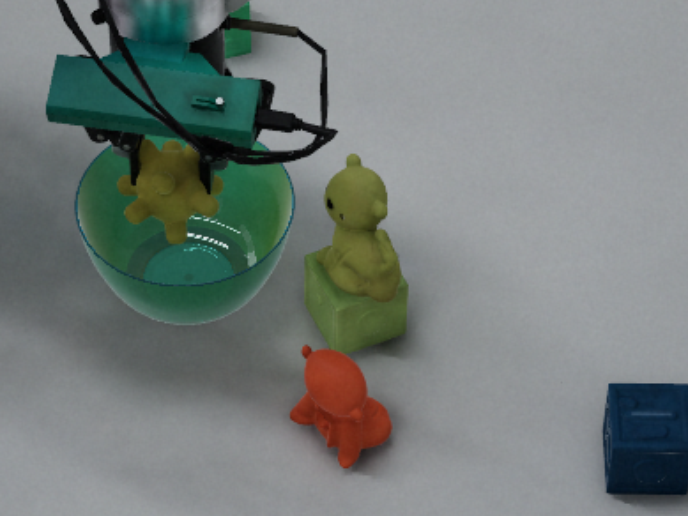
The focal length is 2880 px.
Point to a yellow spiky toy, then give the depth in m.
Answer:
(177, 168), 1.945 m

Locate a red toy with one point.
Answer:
(365, 417)

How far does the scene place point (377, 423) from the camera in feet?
6.33

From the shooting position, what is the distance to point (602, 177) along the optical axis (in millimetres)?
2100

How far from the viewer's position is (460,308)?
2020mm

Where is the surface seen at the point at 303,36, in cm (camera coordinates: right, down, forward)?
(-2.6, -14.1, 183.4)

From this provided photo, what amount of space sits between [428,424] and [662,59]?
39.0cm

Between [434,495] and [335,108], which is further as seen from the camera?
[335,108]

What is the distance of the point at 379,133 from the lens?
83.70 inches

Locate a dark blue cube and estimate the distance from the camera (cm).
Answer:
(635, 424), 189.1 cm

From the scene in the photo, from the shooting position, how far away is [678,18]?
7.234 ft

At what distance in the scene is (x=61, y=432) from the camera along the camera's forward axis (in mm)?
1948

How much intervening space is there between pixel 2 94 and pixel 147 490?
38.1 cm

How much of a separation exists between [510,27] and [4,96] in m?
0.39

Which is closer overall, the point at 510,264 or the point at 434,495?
the point at 434,495

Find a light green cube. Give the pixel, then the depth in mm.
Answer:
(335,315), 1955 mm

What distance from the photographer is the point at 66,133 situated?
2123mm

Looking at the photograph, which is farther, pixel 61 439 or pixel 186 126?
pixel 61 439

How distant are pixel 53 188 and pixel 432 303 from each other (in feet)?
0.96

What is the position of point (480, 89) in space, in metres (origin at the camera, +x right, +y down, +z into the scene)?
(0.102, -0.126, 2.156)

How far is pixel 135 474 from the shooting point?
75.82 inches
